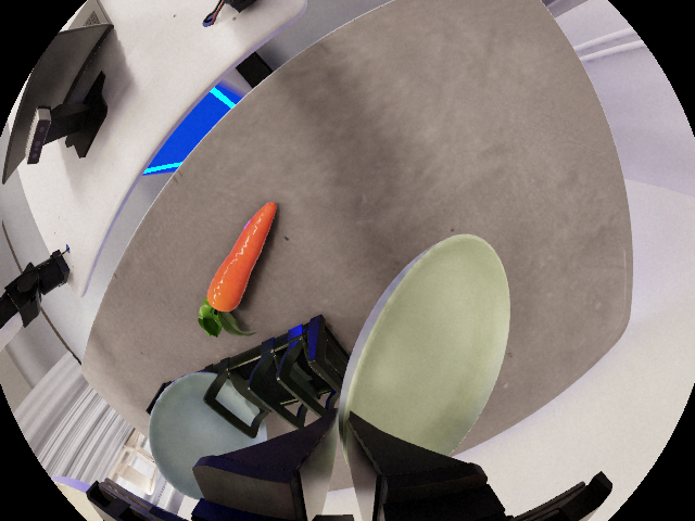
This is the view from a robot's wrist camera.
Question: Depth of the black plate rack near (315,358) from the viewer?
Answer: About 22.7 centimetres

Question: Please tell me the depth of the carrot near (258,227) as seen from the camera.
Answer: About 23.9 centimetres

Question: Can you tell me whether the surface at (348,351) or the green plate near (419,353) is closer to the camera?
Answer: The green plate near (419,353)

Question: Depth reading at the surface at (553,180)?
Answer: About 23.1 centimetres

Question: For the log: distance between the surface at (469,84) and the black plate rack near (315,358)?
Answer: About 32.2 centimetres

